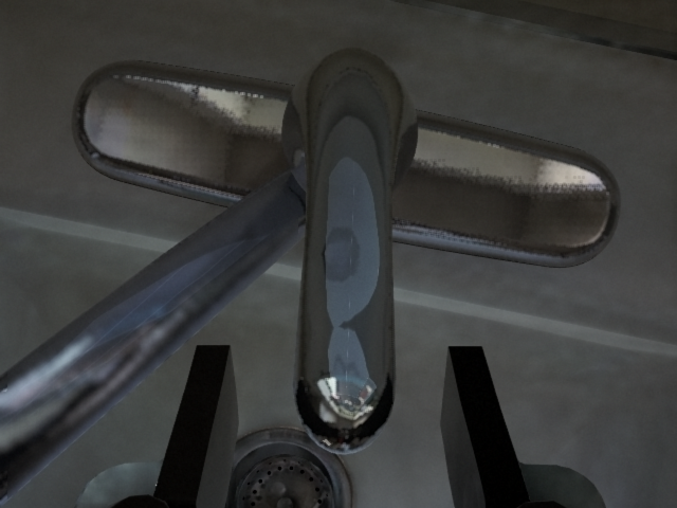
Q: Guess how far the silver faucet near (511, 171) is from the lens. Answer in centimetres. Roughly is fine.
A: 29
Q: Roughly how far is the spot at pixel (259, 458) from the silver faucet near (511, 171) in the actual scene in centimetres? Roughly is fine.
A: 36
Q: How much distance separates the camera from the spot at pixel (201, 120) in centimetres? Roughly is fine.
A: 29
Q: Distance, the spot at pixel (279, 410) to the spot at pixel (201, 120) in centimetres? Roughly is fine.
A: 28
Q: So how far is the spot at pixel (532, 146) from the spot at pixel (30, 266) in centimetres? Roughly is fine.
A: 37
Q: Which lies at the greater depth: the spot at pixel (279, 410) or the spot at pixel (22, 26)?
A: spot at pixel (279, 410)
